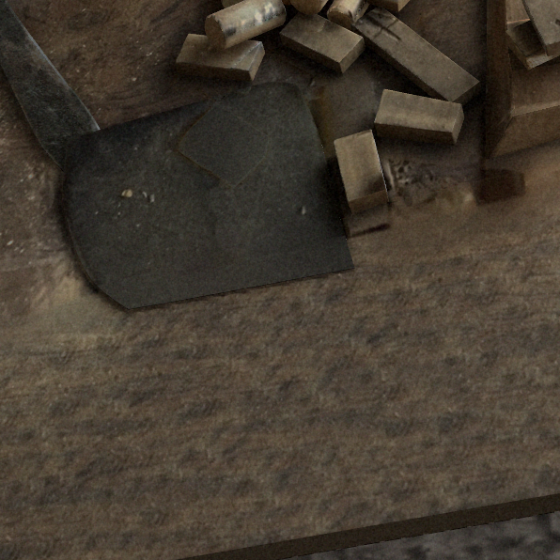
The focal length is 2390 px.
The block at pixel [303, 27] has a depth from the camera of 4.7 feet.
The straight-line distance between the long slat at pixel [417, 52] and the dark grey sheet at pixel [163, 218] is 0.6 feet.
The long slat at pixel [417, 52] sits 4.6 feet from the camera.
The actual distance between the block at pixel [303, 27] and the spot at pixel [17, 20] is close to 0.6 feet.
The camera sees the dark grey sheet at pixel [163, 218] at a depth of 4.5 feet.
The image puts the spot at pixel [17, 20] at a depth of 4.8 feet.
